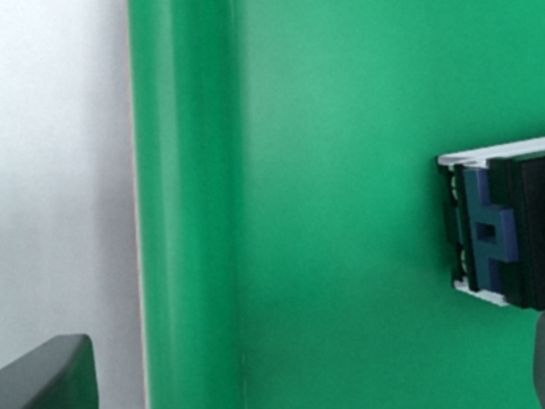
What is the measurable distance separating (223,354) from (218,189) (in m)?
0.033

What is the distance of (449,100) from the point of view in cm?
19.9

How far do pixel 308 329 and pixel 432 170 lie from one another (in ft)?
0.147

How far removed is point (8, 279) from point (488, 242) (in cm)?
10.9

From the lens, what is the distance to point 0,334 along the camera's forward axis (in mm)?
206

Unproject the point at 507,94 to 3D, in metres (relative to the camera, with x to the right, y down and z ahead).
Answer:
(0.053, -0.025, 0.202)

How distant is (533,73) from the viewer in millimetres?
203

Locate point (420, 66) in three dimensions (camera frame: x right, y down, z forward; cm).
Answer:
(3.3, -3.0, 19.7)

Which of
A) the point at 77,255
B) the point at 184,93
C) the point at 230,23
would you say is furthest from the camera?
the point at 77,255

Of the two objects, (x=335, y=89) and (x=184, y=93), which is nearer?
(x=184, y=93)

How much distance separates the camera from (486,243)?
0.576 ft

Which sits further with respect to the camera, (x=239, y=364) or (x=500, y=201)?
(x=239, y=364)

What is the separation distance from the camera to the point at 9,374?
91 millimetres

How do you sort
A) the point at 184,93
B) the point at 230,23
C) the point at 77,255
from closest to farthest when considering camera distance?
the point at 184,93 → the point at 230,23 → the point at 77,255

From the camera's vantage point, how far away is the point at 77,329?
21.0 centimetres

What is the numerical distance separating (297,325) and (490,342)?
0.047m

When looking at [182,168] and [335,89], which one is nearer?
[182,168]

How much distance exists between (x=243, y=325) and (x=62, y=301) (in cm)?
4.7

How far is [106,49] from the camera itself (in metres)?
0.206

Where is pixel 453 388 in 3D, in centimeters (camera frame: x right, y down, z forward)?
(4.2, 4.3, 20.4)

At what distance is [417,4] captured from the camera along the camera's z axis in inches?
7.70

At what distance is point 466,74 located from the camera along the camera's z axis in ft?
0.654
